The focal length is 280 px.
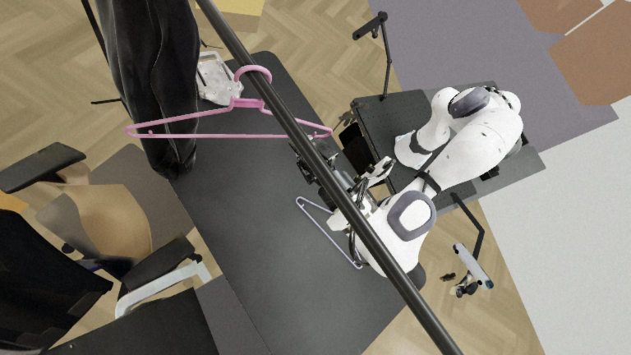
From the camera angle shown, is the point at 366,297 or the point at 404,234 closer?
the point at 404,234

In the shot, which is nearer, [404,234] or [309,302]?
[404,234]

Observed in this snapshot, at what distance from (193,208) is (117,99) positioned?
1.196m

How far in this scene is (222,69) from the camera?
123.5 cm

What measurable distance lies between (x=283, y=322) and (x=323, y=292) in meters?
0.180

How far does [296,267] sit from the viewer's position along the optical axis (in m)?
1.062

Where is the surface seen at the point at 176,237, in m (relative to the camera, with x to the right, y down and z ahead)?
(-0.516, 0.224, 1.049)

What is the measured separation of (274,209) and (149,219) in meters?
0.563

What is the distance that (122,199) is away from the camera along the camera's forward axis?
1091 millimetres

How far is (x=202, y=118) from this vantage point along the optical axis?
114.4 cm

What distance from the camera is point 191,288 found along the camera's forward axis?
1161 mm

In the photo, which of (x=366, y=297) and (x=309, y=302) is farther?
(x=366, y=297)

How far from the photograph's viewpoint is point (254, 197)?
1102 mm

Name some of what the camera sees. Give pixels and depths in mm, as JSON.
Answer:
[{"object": "pink coat hanger", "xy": [234, 101], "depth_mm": 450}, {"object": "clothes rack", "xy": [402, 278], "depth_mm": 350}, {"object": "tan-brown curved sheet", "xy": [111, 232], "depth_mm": 1044}]

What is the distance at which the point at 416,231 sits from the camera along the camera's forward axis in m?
0.539

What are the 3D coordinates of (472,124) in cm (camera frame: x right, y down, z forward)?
(36.2, -12.2, 65.0)

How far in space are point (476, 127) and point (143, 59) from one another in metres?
0.769

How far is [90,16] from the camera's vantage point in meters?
1.217
